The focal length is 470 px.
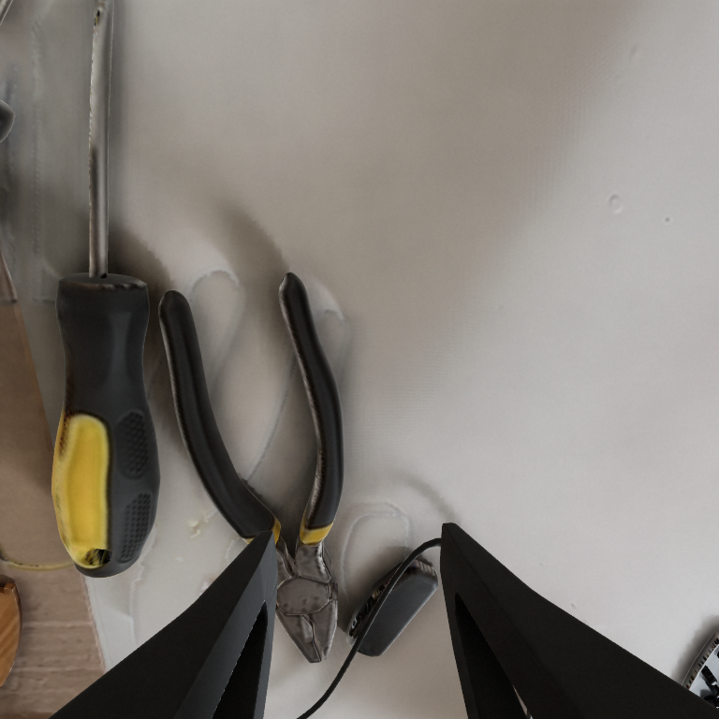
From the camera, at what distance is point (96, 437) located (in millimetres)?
131

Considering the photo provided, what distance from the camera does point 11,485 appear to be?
0.160 m

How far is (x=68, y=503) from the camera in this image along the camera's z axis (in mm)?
133

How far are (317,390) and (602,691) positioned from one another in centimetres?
9.9

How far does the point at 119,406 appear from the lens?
0.432 feet

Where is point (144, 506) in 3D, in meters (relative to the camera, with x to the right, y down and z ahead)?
(-0.066, 0.045, 0.144)

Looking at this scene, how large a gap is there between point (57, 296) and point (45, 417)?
0.175 ft

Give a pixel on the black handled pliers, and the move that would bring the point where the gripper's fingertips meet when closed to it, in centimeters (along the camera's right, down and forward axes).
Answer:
(219, 476), offset (-4.5, -0.7, 3.9)

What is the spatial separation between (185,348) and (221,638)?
84 millimetres

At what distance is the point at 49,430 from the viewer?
0.511ft

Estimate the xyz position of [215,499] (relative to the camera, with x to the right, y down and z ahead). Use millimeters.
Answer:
(-47, 46, 152)

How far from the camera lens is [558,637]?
0.205 feet

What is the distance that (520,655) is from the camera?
0.209 ft

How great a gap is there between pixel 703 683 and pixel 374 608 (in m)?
0.172

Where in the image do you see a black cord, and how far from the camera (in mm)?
[407,561], 164 mm

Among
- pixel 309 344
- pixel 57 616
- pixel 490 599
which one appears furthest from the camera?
pixel 57 616

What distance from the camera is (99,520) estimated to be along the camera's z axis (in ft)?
0.446

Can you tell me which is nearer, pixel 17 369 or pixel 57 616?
pixel 17 369

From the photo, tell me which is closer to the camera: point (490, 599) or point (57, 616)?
point (490, 599)
